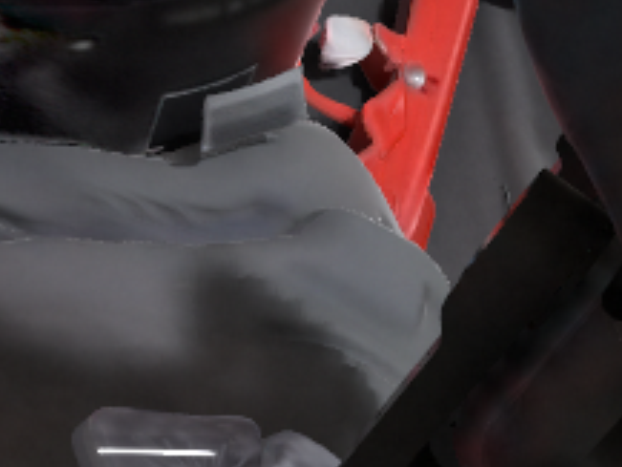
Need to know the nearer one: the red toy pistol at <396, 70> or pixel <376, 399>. pixel <376, 399>
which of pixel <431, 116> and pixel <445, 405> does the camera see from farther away pixel <431, 116>
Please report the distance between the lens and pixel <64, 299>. ~26.9 centimetres
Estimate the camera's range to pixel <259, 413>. ~26.0 centimetres
